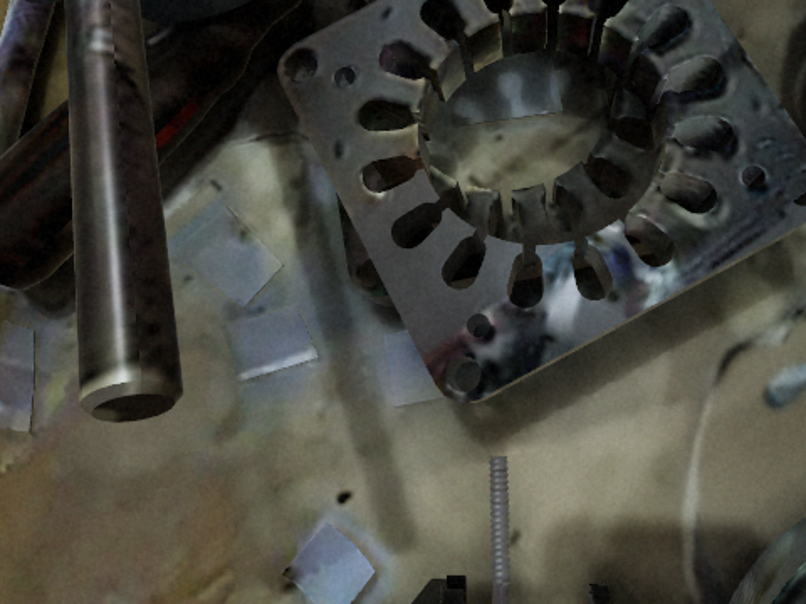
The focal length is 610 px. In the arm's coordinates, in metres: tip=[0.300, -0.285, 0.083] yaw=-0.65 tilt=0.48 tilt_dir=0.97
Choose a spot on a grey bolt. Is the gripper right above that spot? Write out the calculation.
Grey bolt: pixel (501, 494)
Spot straight below the gripper: (527, 563)
Error right in the picture ≈ -0.006 m
Error up in the picture ≈ 0.013 m
Picture right, in the arm's axes = (cos(yaw), sin(yaw)) = (cos(-0.65), sin(-0.65)) = (0.796, -0.605)
Picture up, in the arm's axes = (-sin(yaw), cos(yaw)) = (0.605, 0.796)
Move = error right × picture right + error up × picture up = -0.006 × (0.796, -0.605) + 0.013 × (0.605, 0.796) = (0.003, 0.014) m
Target = tip + move = (0.300, -0.285) + (0.003, 0.014) = (0.303, -0.271) m
Length of the move = √(0.003² + 0.014²) = 0.014 m
Lined up (within 0.02 m)? 0.014 < 0.02, so yes
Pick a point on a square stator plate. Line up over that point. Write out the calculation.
Square stator plate: pixel (392, 41)
Spot straight below the gripper: (527, 563)
Error right in the picture ≈ -0.026 m
Error up in the picture ≈ 0.096 m
Picture right, in the arm's axes = (cos(yaw), sin(yaw)) = (cos(-0.65), sin(-0.65)) = (0.796, -0.605)
Picture up, in the arm's axes = (-sin(yaw), cos(yaw)) = (0.605, 0.796)
Move = error right × picture right + error up × picture up = -0.026 × (0.796, -0.605) + 0.096 × (0.605, 0.796) = (0.037, 0.092) m
Target = tip + move = (0.300, -0.285) + (0.037, 0.092) = (0.337, -0.193) m
Length of the move = √(0.037² + 0.092²) = 0.099 m
Lined up before moving (within 0.02 m)? 0.099 ≥ 0.02, so no
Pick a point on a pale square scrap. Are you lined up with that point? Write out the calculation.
Pale square scrap: pixel (314, 571)
Spot straight below the gripper: (527, 563)
Error right in the picture ≈ -0.043 m
Error up in the picture ≈ -0.003 m
Picture right, in the arm's axes = (cos(yaw), sin(yaw)) = (cos(-0.65), sin(-0.65)) = (0.796, -0.605)
Picture up, in the arm's axes = (-sin(yaw), cos(yaw)) = (0.605, 0.796)
Move = error right × picture right + error up × picture up = -0.043 × (0.796, -0.605) + (-0.003) × (0.605, 0.796) = (-0.036, 0.024) m
Target = tip + move = (0.300, -0.285) + (-0.036, 0.024) = (0.264, -0.261) m
Length of the move = √((-0.036)² + 0.024²) = 0.043 m
Lined up (within 0.02 m)? 0.043 ≥ 0.02, so no
